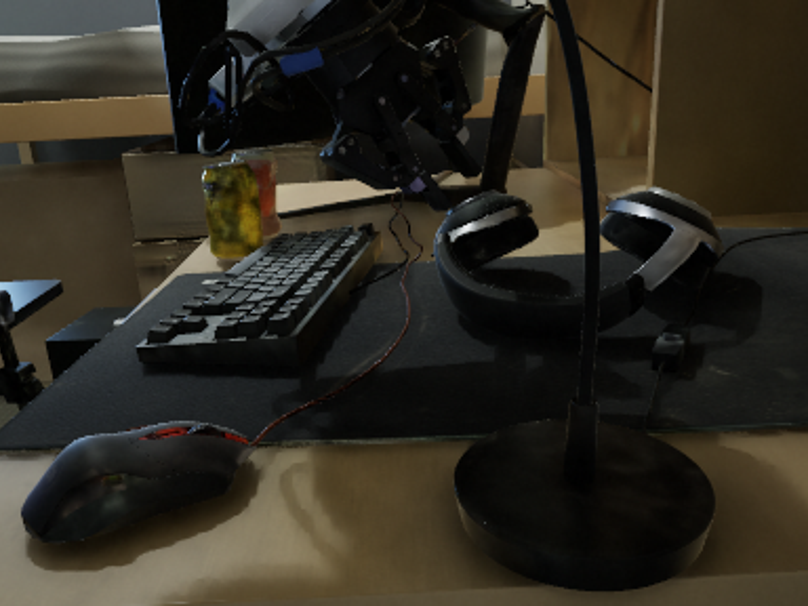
What does the black computer mouse at (194, 474) measure across? Measure in centimetres. Answer in JSON. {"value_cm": 4.8}
which of the yellow can at (240, 230) and the black headphones at (478, 236) does the camera see from farther away
Answer in JSON. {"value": "yellow can"}
Camera-wise, the black computer mouse at (194, 474) or the black gooseneck lamp at (630, 520), which is closer? Answer in JSON. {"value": "black gooseneck lamp"}
